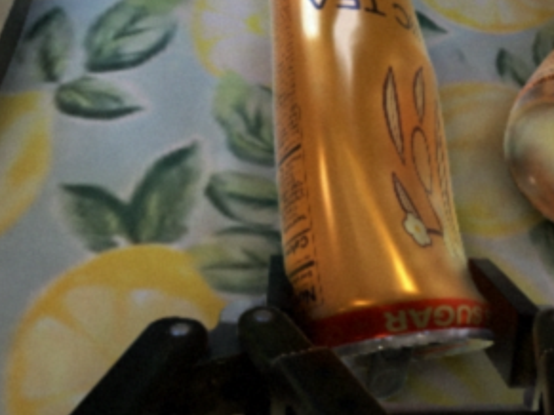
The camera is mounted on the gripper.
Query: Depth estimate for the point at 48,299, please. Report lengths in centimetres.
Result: 17.8cm.
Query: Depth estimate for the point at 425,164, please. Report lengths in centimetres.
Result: 15.7cm.
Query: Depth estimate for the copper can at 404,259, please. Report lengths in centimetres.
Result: 12.4cm.
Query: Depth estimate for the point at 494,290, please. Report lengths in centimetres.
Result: 14.1cm.
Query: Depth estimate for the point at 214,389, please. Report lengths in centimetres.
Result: 11.4cm.
